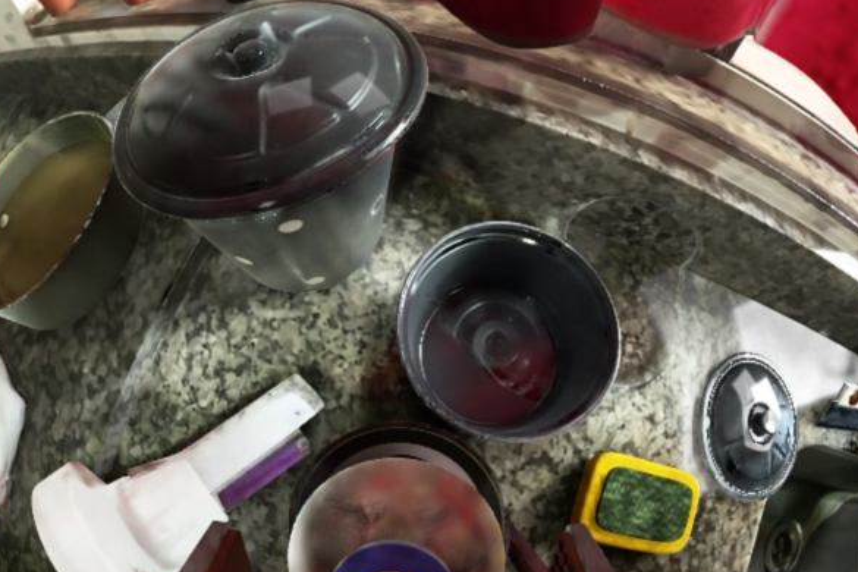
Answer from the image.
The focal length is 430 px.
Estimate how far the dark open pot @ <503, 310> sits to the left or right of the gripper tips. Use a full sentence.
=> The off-center distance of the dark open pot @ <503, 310> from the gripper centerline is 8 centimeters right.
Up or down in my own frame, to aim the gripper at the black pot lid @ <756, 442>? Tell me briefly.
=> Go down.
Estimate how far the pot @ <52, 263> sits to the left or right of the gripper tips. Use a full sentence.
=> The off-center distance of the pot @ <52, 263> from the gripper centerline is 29 centimeters left.
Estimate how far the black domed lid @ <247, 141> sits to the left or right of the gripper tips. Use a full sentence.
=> The off-center distance of the black domed lid @ <247, 141> from the gripper centerline is 7 centimeters left.
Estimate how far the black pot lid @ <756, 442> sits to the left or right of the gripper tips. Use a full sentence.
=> The off-center distance of the black pot lid @ <756, 442> from the gripper centerline is 30 centimeters right.
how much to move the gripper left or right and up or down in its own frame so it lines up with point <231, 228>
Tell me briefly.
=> It's 9 centimeters left and 7 centimeters up.
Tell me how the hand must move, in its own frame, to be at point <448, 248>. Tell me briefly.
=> You'd move 3 centimeters right, 5 centimeters up and 19 centimeters forward.
